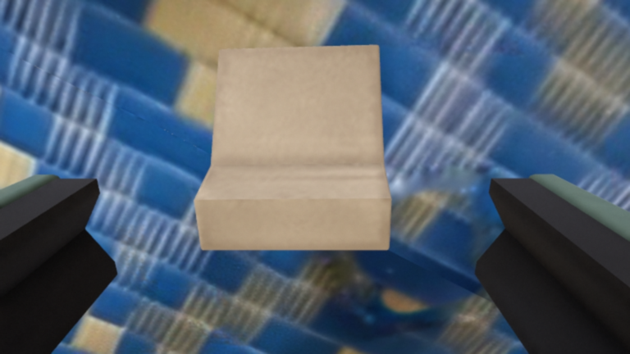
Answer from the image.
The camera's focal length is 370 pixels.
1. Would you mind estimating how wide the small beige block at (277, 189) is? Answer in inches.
1.9 in
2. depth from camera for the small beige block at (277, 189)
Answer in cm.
9.2 cm
